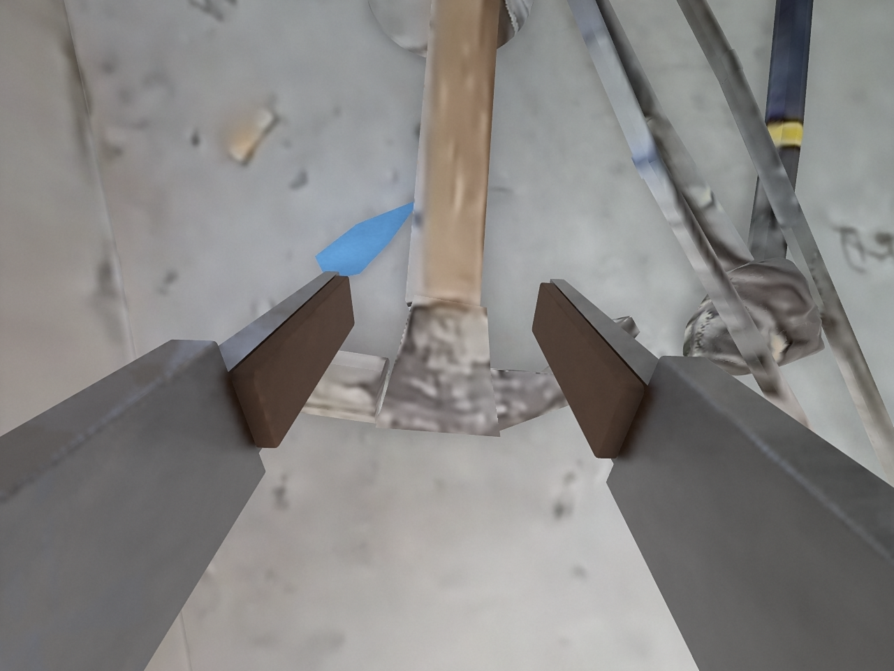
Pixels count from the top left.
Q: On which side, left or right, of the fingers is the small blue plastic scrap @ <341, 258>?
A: left
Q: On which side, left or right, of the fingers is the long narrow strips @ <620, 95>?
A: right
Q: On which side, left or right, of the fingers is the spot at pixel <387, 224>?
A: left
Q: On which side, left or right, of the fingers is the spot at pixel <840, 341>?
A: right
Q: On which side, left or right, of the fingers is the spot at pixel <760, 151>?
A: right
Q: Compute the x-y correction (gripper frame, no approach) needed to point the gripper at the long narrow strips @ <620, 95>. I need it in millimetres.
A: 58 to the right, 55 up
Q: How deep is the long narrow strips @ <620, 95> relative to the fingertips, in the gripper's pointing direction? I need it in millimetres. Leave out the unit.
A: 48
